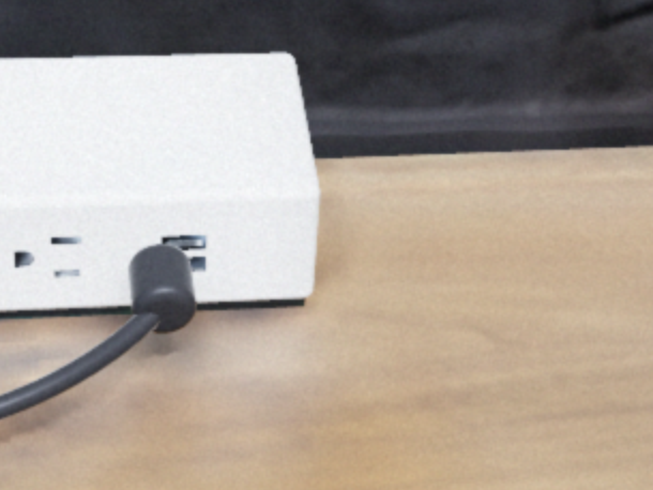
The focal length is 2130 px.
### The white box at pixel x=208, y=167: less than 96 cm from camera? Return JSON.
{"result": true}

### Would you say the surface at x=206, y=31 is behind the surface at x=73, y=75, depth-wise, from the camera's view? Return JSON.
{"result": true}

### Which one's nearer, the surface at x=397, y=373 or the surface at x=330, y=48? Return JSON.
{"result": "surface at x=397, y=373"}

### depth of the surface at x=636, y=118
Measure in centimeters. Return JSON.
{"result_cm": 82.0}

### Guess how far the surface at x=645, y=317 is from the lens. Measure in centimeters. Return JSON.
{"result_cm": 65.3}

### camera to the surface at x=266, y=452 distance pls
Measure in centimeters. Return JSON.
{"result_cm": 60.3}

